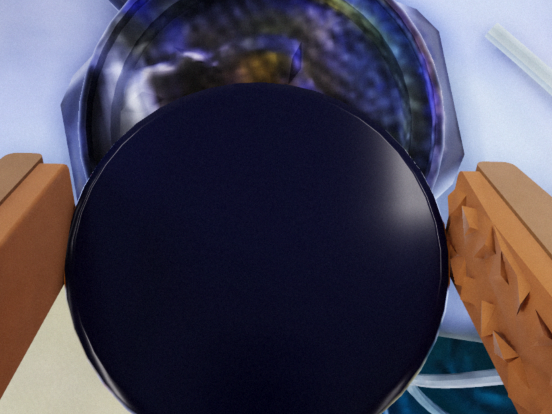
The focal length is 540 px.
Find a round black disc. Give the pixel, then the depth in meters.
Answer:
(310,248), 0.062 meters

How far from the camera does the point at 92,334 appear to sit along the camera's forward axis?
0.189 ft

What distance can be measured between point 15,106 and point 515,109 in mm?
78

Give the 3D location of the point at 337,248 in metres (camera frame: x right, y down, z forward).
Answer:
(0.007, 0.005, 0.062)

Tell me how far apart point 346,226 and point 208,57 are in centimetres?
3.1

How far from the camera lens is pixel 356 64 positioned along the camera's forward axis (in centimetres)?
7.5

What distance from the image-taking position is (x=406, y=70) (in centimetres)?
7.2

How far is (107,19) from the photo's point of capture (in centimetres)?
8.4

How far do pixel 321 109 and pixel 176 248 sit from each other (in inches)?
0.98

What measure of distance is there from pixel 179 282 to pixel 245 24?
3.8 cm

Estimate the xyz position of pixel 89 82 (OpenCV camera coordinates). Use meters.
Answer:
(-0.024, -0.016, 0.070)

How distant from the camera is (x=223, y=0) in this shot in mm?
75

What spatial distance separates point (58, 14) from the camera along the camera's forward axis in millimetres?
84

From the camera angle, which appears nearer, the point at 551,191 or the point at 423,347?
the point at 423,347

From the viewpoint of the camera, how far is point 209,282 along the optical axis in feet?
0.197

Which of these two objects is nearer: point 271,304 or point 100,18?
point 271,304

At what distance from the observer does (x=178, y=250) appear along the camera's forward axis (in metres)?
0.061

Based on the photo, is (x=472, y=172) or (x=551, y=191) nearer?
(x=472, y=172)
